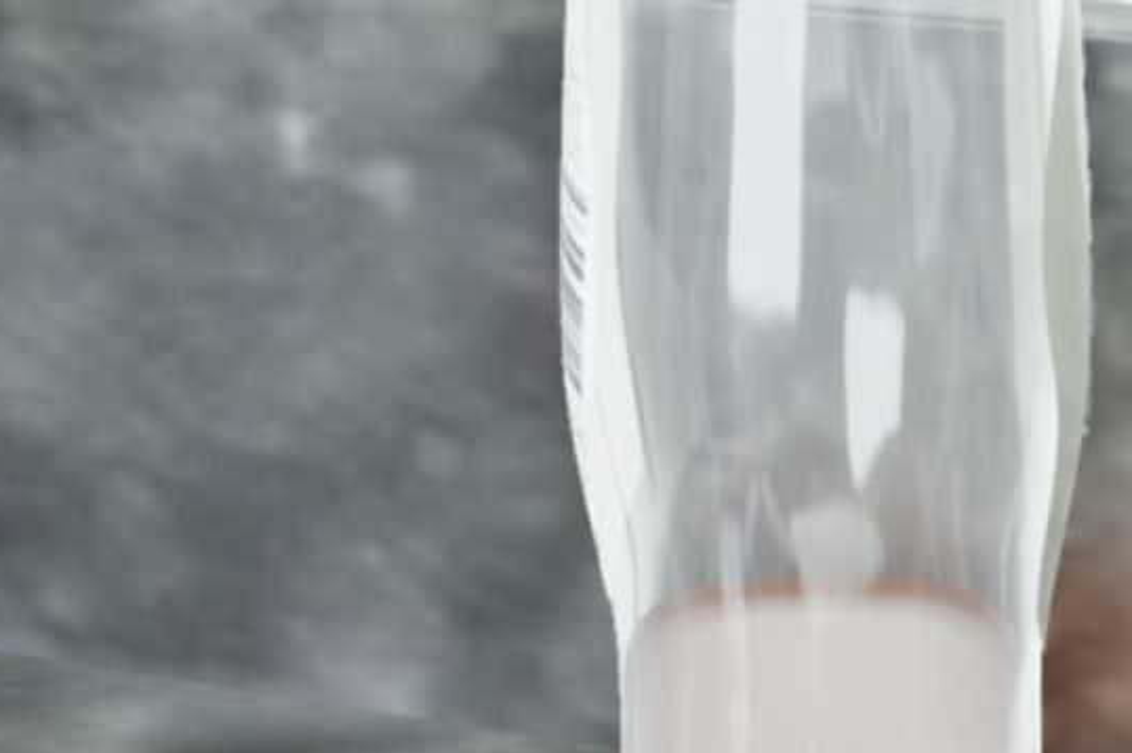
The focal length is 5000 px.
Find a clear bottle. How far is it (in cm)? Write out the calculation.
Pixel: (836, 484)
Endpoints: (595, 543), (1062, 543)
Span in the image = 1062 - 595 = 467 px
True span ≈ 5.0 cm
Depth = focal length × true span / span in the image = 5000 × 5.0 / 467 = 53.5 cm
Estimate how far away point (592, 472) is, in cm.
53.2
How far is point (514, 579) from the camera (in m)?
0.64
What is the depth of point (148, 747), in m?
0.65
